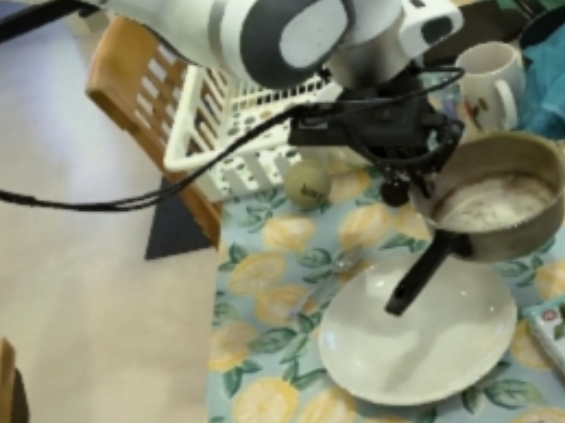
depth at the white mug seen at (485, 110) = 112.0 cm
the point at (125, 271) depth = 245.6 cm
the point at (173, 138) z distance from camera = 121.0 cm
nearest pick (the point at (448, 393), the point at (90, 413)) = The point at (448, 393)
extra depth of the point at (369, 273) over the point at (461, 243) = 17.4 cm
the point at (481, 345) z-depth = 85.4 cm
